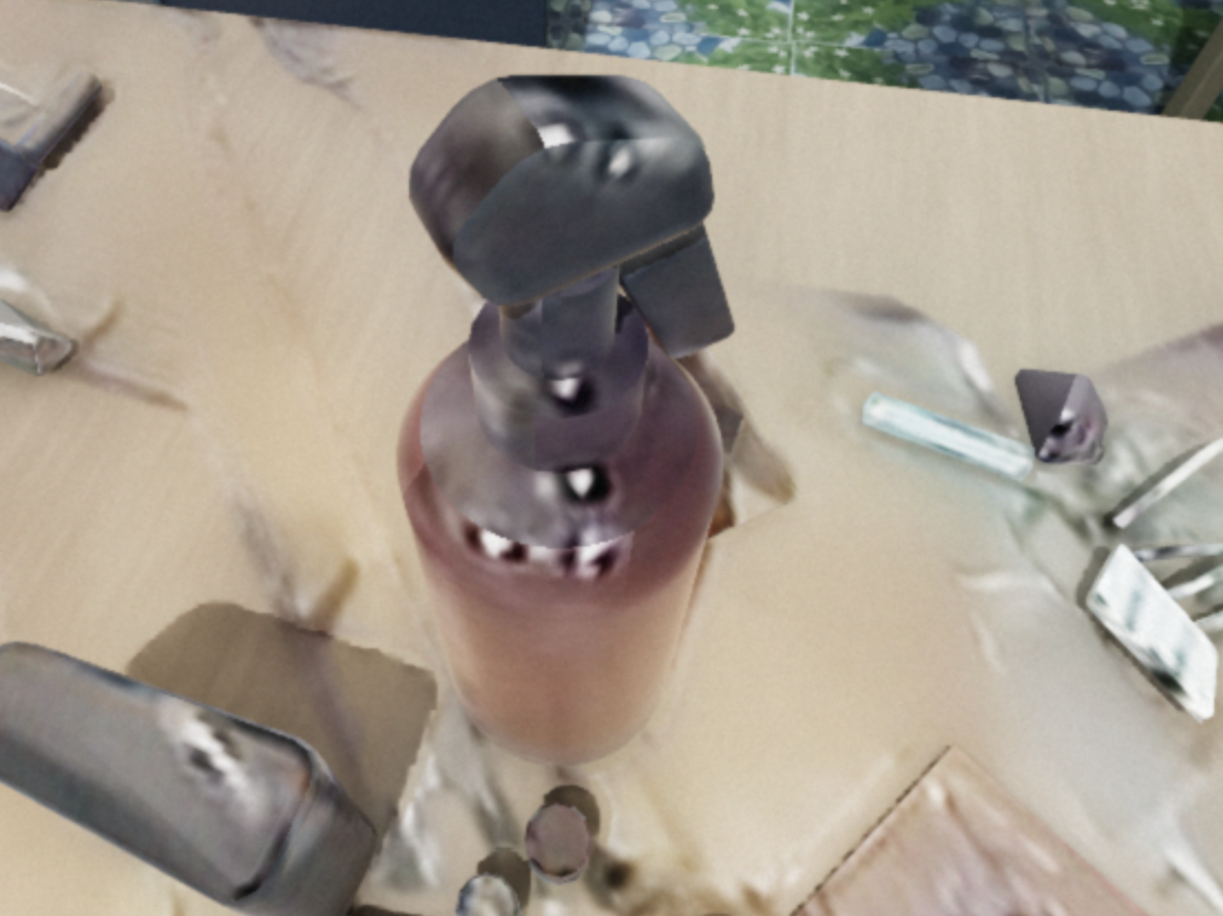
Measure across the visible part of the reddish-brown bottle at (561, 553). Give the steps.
Real span: about 5.1 cm
Endpoints: (417, 553), (700, 553)
Apparent span = 700 - 417 = 283 px
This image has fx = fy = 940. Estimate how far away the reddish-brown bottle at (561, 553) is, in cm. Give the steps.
Distance = focal length * real span / apparent span = 940 * 5.1 / 283 = 16.9 cm
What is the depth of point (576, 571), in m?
0.155
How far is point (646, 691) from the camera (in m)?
0.219
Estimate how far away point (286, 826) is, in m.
0.174
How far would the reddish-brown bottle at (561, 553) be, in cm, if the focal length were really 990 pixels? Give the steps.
Distance = focal length * real span / apparent span = 990 * 5.1 / 283 = 17.8 cm
